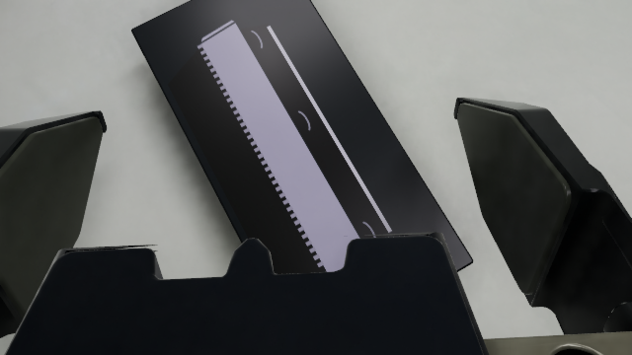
Is the point at 313,235 farther from the camera than the point at 22,353, or is it the other way around? The point at 313,235 is the more distant one.
Compare the point at 478,196 with the point at 301,182: which one is closer to the camera? The point at 478,196 is nearer.
How far is the point at 488,166 from the point at 413,176? Round it. I get 3 centimeters.
How far is the point at 413,176 from where the picture was taken? Round it. The depth is 13 centimeters.
Please report the distance between the lens and the point at 488,166. Round it. Depth: 10 centimeters.
